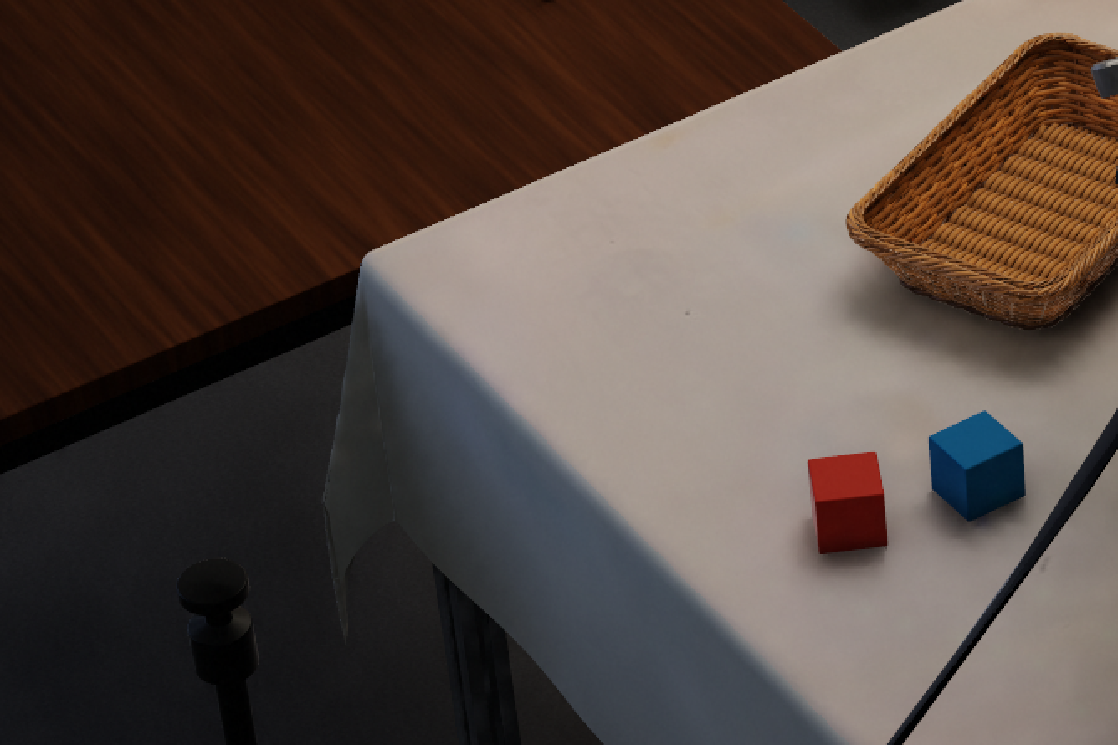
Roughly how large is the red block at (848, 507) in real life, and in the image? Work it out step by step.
True size ≈ 6.8 cm
Edge pixels: (842, 455), (853, 550)
Size in pixels = √((853 − 842)² + (550 − 455)²) = 96 px
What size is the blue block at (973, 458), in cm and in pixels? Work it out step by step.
True size ≈ 6.7 cm
Edge pixels: (957, 423), (997, 508)
Size in pixels = √((997 − 957)² + (508 − 423)²) = 94 px
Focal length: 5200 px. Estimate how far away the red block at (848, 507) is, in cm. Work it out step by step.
Distance from the camera = focal length × true size / size in pixels = 5200 × 6.8 / 96 = 368.3 cm
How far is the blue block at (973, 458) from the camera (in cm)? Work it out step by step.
Distance from the camera = focal length × true size / size in pixels = 5200 × 6.7 / 94 = 370.6 cm
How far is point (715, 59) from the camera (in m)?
4.23
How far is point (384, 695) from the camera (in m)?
4.76
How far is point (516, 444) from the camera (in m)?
3.88
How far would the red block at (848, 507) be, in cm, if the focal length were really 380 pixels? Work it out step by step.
Distance from the camera = focal length × true size / size in pixels = 380 × 6.8 / 96 = 26.9 cm
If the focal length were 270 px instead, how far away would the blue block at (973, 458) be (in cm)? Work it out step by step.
Distance from the camera = focal length × true size / size in pixels = 270 × 6.7 / 94 = 19.2 cm
